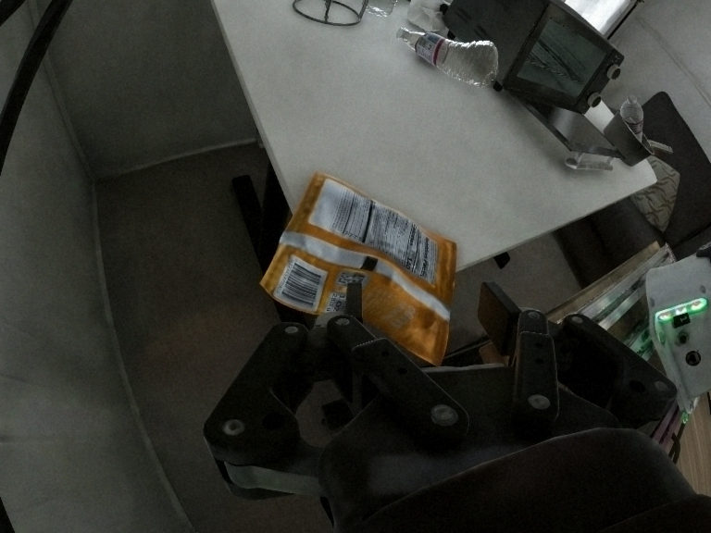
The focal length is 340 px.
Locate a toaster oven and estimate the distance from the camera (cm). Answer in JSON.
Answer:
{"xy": [578, 56], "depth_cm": 54.7}

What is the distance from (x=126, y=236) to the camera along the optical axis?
36.68 inches

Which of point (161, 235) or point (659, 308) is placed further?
point (161, 235)

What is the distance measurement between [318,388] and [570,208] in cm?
79.9

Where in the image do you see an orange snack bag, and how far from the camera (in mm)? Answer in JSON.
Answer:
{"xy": [343, 228], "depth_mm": 254}

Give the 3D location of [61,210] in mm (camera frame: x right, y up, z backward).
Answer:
(-734, 140, -610)

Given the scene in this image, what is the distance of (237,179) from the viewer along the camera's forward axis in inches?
43.90

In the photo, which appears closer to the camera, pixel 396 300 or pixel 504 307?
pixel 504 307

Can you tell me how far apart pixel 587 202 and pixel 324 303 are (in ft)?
1.641

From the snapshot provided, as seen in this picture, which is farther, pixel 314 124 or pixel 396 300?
pixel 314 124

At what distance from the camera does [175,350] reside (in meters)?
0.852

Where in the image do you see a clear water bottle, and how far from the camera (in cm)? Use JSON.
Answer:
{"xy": [636, 116], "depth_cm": 55.9}

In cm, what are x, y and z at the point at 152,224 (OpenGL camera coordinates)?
(-67.6, 14.0, -97.9)

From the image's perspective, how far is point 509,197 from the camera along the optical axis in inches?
15.40

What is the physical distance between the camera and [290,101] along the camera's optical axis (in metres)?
0.345

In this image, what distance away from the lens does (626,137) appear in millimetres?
606

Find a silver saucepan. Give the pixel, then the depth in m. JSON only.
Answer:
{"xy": [617, 126], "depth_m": 0.624}

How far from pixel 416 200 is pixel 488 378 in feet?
0.866

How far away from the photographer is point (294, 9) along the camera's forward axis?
45.2 cm

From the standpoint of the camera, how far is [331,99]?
1.202 feet

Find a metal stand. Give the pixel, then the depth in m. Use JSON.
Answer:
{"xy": [361, 13], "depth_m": 0.483}

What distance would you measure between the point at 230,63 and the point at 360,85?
0.737 metres
